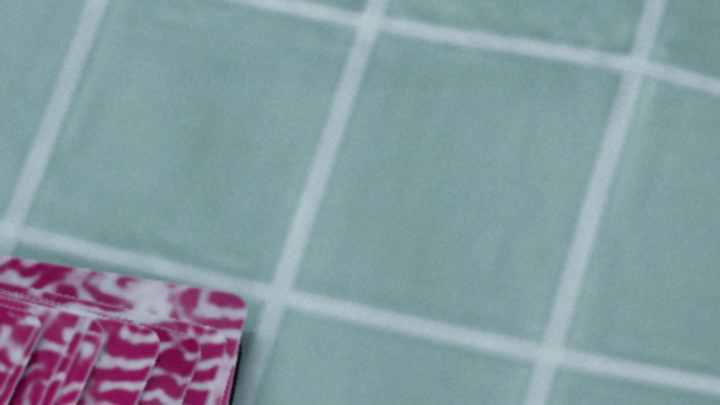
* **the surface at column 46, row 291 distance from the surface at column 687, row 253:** 87 mm
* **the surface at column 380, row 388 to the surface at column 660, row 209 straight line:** 47 mm
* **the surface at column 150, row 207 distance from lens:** 768 mm
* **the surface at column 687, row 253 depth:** 760 mm
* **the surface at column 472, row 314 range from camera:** 757 mm
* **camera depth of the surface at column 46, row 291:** 753 mm
